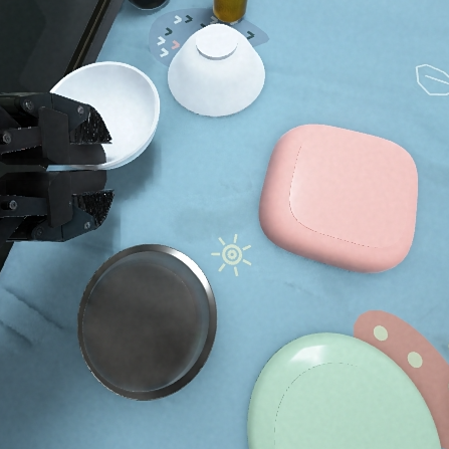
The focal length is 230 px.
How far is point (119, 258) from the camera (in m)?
0.214
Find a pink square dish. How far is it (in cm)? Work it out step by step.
Location: (349, 202)
Edges: (325, 262), (358, 131)
Apparent size = √((358 - 325)² + (262 - 131)²) = 135 px
Physical size ≈ 12.2 cm
Distance from the camera = focal length · physical size / apparent size = 230 · 12.2 / 135 = 20.8 cm
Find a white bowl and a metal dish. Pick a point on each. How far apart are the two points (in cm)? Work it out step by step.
White bowl: at (227, 69), depth ≈ 22.4 cm
Metal dish: at (160, 296), depth ≈ 18.7 cm
Gap across the image ≈ 21.1 cm
Depth gap = 22.4 - 18.7 = 3.7 cm
Straight-line distance = √(gap across the image² + depth gap²) = √(21.1² + 3.7²) = 21.4 cm
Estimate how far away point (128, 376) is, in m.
0.173
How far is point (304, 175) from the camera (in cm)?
20.0
